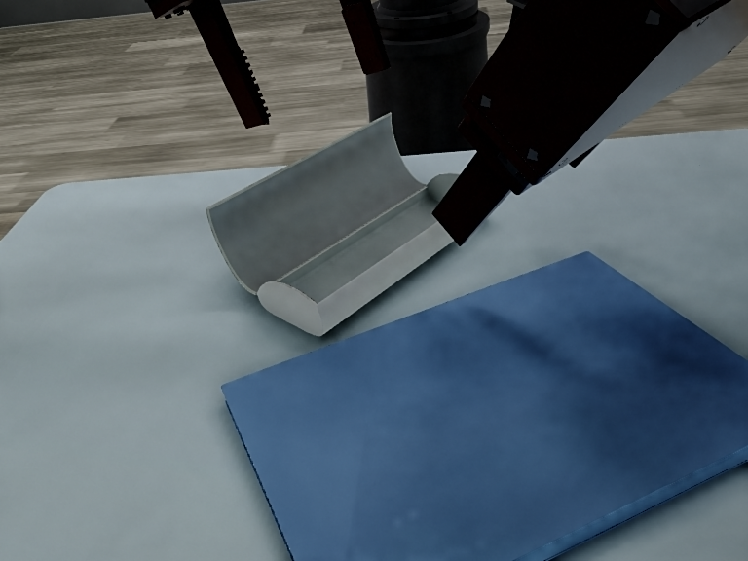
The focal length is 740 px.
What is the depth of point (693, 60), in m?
0.29
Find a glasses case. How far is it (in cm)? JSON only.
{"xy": [360, 205], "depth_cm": 47.6}
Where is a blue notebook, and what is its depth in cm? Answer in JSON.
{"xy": [483, 413], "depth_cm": 31.6}
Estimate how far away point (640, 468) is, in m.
0.28
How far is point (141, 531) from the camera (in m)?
0.30
